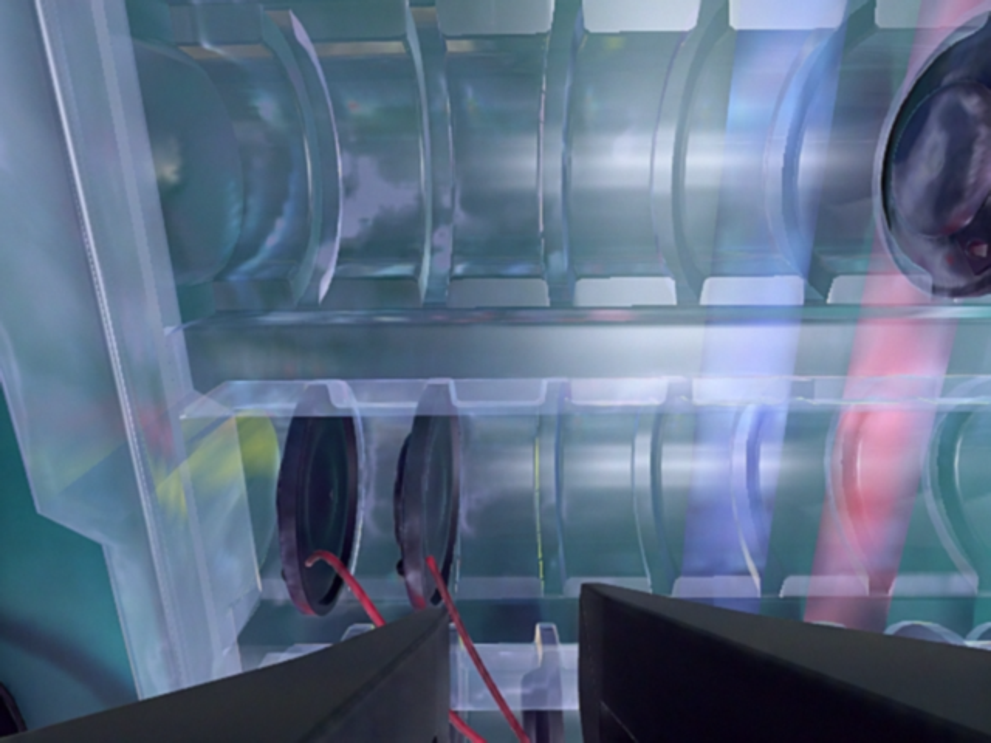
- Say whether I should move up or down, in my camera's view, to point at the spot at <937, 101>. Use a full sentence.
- To point right at the spot at <937, 101>, the image-frame shift for the gripper is up.
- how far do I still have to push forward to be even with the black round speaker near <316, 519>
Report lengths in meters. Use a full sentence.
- The along-axis distance from the fingertips to the black round speaker near <316, 519> works out to 0.033m.
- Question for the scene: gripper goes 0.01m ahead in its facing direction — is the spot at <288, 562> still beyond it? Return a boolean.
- True
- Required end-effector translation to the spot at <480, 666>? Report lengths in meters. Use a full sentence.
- The fingertips will meet the spot at <480, 666> after a gripper-frame move of 0.004m to the left, 0.014m down and 0.020m forward.
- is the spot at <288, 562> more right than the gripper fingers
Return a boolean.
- False
